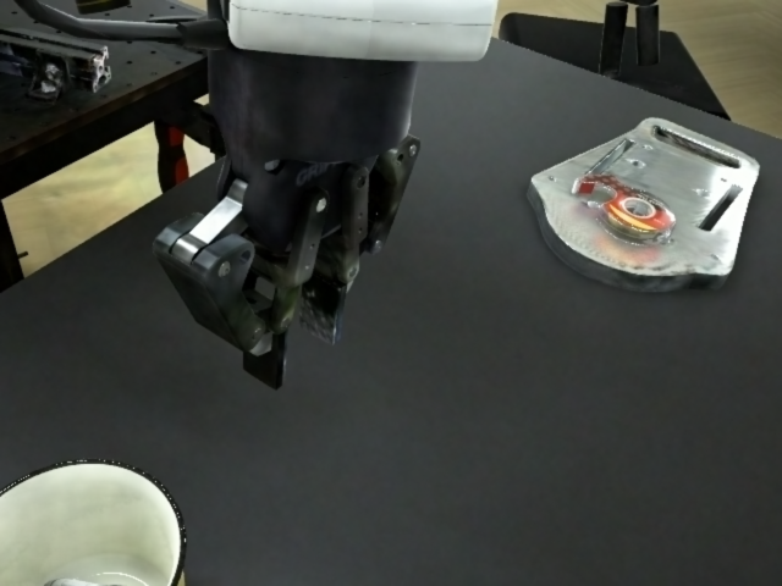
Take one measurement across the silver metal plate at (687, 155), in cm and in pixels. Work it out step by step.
Real span ≈ 19.1 cm
Edges: (534, 174), (741, 231)
Span in pixels = √((741 − 534)² + (231 − 174)²) = 215 px
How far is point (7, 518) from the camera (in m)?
0.331
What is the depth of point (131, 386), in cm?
48.6
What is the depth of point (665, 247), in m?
0.636
